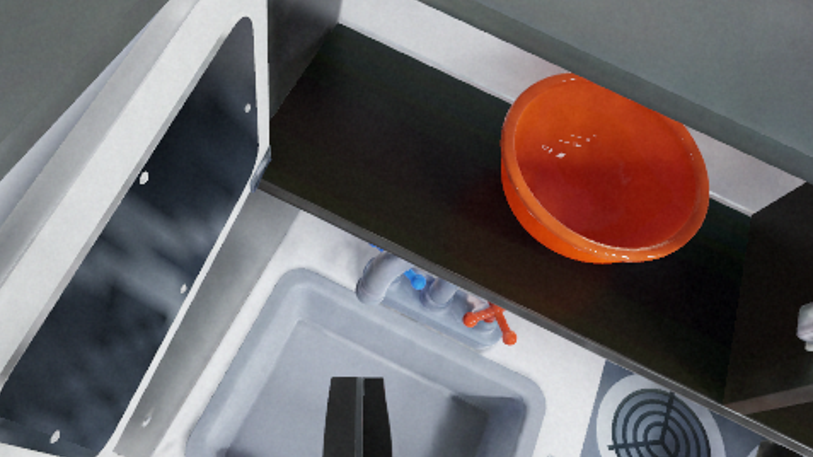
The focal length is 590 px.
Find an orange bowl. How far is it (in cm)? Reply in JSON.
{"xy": [626, 198], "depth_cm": 33.4}
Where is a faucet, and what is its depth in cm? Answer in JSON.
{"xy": [384, 270], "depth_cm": 36.9}
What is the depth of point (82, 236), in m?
0.156
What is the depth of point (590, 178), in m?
0.345
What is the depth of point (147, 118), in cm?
16.7
